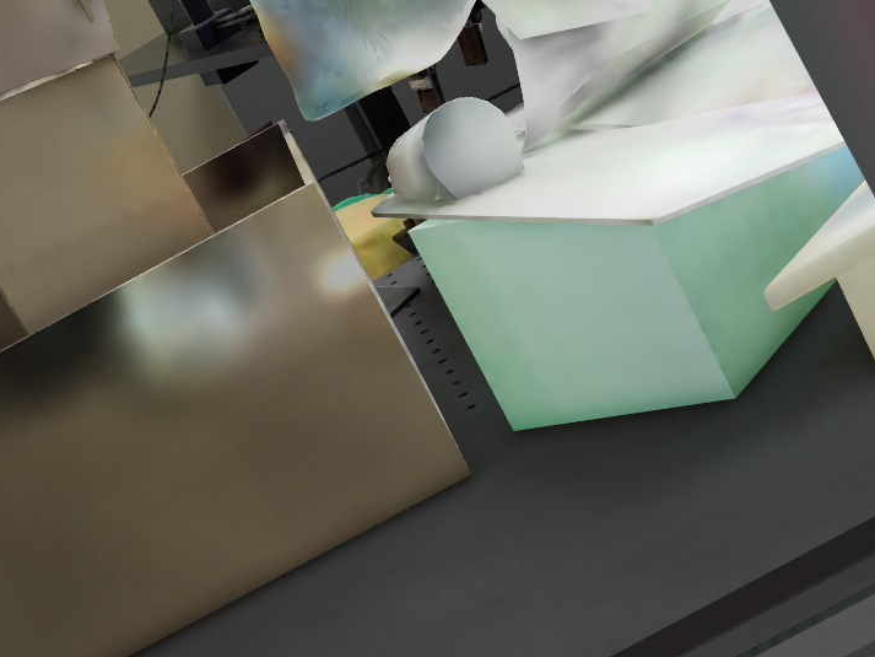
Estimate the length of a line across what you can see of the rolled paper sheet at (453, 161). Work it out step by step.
Actual size ≈ 4.5 cm
Edge pixels: (432, 112), (468, 195)
Size in the image = sqrt((468 - 432)^2 + (195 - 112)^2) = 90 px
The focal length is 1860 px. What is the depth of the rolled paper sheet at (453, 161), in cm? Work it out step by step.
Distance = focal length * actual size / size in the image = 1860 * 4.5 / 90 = 93.0 cm
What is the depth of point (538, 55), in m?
0.985
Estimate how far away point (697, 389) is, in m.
0.868
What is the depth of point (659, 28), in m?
1.000
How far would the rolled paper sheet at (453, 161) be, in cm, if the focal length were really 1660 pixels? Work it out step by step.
Distance = focal length * actual size / size in the image = 1660 * 4.5 / 90 = 83.0 cm
